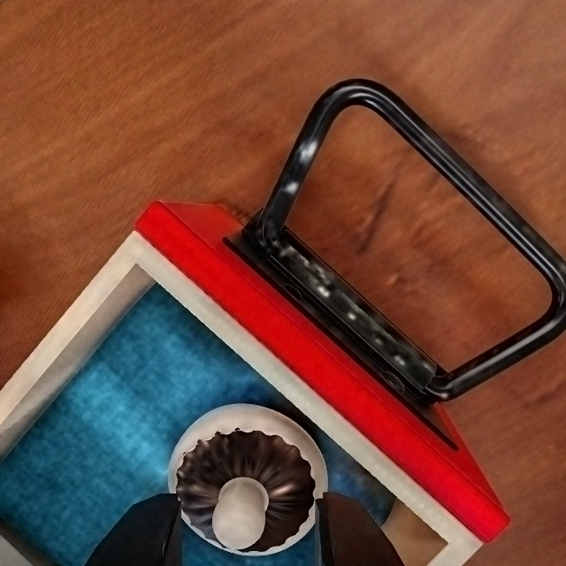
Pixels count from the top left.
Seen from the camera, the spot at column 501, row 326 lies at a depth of 23.2 cm.
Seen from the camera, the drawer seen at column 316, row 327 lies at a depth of 16.8 cm.
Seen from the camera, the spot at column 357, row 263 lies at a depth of 23.3 cm.
